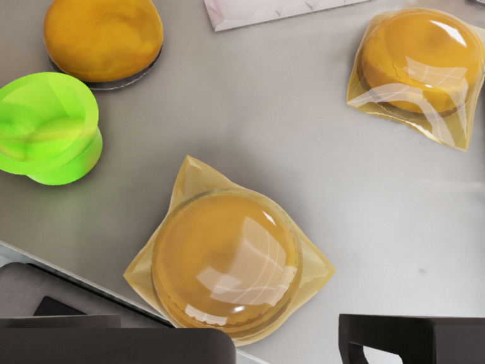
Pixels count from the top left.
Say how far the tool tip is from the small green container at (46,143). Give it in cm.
roughly 18.9 cm
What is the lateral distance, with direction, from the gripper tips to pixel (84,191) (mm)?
98 mm left
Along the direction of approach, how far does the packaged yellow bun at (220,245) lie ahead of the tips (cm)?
roughly 4.6 cm
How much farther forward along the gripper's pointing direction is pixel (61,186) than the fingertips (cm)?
roughly 10.3 cm
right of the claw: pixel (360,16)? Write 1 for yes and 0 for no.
1
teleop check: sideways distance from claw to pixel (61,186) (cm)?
11.4 cm left
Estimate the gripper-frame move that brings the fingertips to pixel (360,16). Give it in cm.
10.1 cm right, 18.4 cm up, 17.3 cm forward
